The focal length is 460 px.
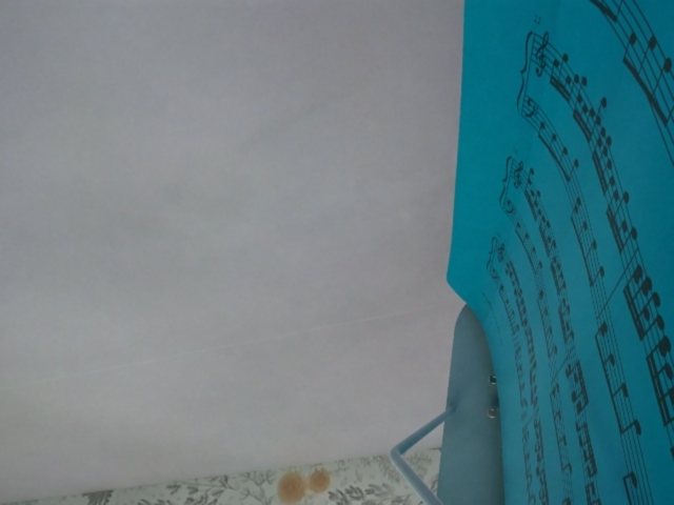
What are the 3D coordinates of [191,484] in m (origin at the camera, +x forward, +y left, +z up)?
(0.670, 0.212, -0.337)

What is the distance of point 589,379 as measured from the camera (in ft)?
0.30

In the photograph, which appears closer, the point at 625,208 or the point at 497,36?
the point at 625,208

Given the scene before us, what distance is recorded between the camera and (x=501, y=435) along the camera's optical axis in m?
0.18

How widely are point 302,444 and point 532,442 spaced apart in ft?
1.58

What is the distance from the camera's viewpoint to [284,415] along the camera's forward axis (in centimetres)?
48.8

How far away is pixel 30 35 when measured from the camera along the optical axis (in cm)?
16.8

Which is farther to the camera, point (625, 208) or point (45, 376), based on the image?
point (45, 376)

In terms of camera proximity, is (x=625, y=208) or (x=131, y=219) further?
(x=131, y=219)

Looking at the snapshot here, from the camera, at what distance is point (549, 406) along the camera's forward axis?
0.394 feet

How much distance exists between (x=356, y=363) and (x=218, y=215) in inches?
8.19

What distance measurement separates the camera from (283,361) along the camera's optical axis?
0.39 meters

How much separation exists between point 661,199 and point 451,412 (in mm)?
143

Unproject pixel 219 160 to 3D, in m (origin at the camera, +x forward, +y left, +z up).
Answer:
(0.218, 0.055, 0.044)

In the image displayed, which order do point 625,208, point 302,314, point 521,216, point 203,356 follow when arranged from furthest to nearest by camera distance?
point 203,356 > point 302,314 > point 521,216 > point 625,208

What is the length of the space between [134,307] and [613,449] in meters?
0.30

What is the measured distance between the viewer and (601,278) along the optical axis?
85 mm

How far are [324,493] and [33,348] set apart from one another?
0.43m

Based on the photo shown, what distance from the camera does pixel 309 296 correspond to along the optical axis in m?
0.31

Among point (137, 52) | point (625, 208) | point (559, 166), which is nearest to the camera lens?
point (625, 208)

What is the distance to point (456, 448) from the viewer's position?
7.33 inches

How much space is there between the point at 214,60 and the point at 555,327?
0.501ft

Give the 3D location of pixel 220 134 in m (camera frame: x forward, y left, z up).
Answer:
(0.206, 0.052, 0.053)
